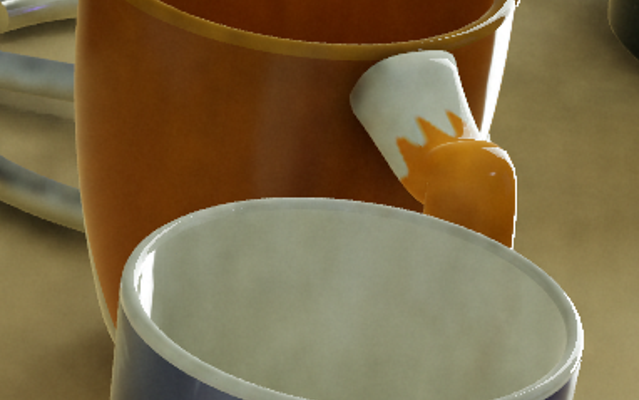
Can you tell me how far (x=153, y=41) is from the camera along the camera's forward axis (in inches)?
32.77

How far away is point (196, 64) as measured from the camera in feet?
2.717

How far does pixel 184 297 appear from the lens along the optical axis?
0.753m

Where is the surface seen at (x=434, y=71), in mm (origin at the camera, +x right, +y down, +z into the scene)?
(22, -24, 822)

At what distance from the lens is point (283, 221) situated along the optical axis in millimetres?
760

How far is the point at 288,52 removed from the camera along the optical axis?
0.822 meters

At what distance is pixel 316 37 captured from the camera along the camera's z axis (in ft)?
2.977

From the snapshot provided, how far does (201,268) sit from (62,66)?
0.809 ft

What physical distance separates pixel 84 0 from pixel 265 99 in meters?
0.048

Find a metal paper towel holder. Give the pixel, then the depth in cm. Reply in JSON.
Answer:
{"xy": [9, 179], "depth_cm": 94.7}

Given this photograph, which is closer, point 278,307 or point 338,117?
point 278,307

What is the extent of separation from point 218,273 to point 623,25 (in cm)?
33.3

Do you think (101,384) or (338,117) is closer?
(338,117)

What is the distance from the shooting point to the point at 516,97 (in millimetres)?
1040

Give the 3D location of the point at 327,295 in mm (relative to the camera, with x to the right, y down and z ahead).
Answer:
(1, 17, 767)

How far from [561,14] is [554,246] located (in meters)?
0.132

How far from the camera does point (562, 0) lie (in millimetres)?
1097

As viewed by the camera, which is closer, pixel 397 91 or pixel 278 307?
pixel 278 307
